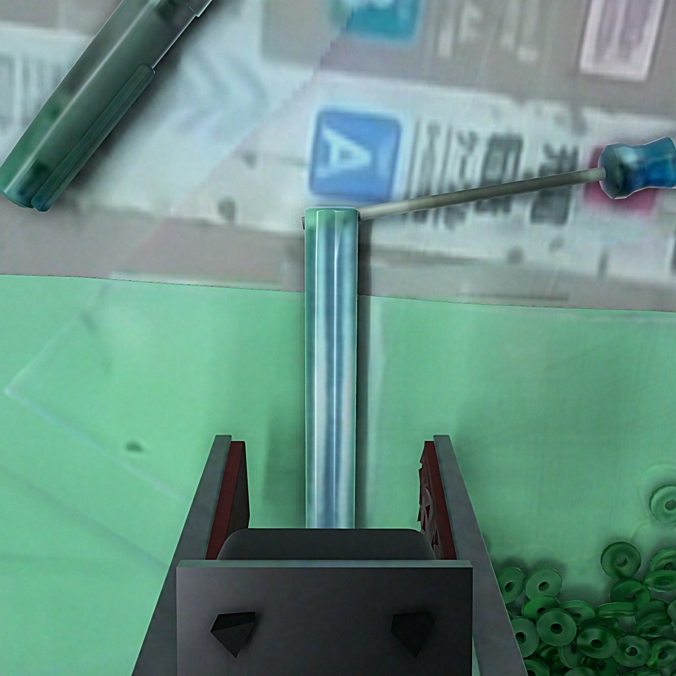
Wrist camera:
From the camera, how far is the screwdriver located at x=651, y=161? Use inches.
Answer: 6.6 inches
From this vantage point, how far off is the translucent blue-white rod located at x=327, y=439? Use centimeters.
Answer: 18.2 centimeters
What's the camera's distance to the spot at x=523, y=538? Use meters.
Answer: 0.199 meters
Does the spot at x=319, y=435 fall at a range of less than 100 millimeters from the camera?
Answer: No
